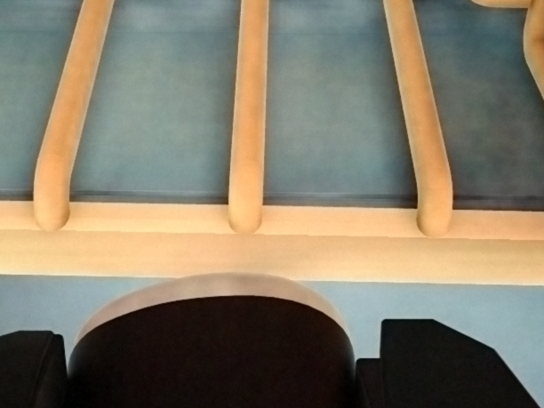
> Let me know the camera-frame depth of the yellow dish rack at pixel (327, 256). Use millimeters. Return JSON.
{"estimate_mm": 140}
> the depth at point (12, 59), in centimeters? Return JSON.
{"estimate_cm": 17.8}
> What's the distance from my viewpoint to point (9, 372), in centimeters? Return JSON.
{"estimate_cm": 10.0}
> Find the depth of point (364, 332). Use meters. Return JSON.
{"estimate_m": 0.228}
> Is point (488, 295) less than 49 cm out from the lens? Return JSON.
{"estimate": true}
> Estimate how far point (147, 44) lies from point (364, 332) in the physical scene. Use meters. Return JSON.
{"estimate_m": 0.083}
